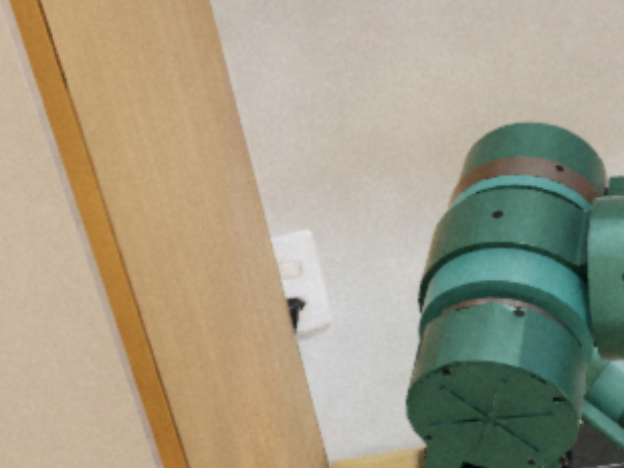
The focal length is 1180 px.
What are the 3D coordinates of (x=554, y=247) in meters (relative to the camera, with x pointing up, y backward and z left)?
(-0.006, -0.506, -0.105)

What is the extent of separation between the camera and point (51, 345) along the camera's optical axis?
80.1cm

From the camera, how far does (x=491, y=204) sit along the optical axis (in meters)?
0.527

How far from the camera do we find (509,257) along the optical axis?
50.4 cm

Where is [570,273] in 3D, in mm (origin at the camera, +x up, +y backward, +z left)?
(-17, -506, -112)

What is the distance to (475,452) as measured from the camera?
50.7cm

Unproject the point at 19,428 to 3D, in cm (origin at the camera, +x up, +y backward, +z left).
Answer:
(-13.7, -82.7, 20.5)

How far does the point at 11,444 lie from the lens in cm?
83.2

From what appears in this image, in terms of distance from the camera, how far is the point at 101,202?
0.778 meters

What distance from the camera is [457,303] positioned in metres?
0.510

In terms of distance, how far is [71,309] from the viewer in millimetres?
789

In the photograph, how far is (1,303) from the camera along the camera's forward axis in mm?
792
